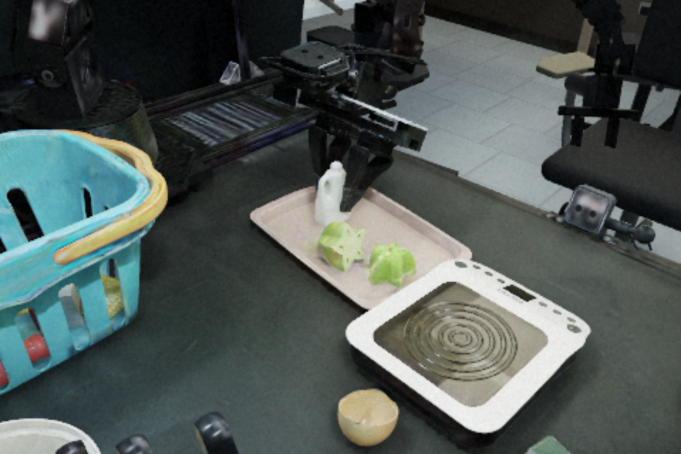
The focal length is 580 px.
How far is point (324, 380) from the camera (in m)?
0.48
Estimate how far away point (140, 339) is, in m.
0.50
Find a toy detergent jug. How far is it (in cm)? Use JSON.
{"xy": [331, 202], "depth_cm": 62.8}
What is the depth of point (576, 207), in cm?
67.2
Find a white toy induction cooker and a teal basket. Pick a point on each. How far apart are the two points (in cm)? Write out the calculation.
White toy induction cooker: at (485, 357), depth ~ 46.5 cm
Teal basket: at (114, 180), depth ~ 47.7 cm
Difference in the image plane ~ 33.8 cm
Depth difference = 47.7 - 46.5 = 1.2 cm
Total distance = sqrt(difference in the image plane**2 + depth difference**2) = sqrt(33.8**2 + 1.2**2) = 33.8 cm
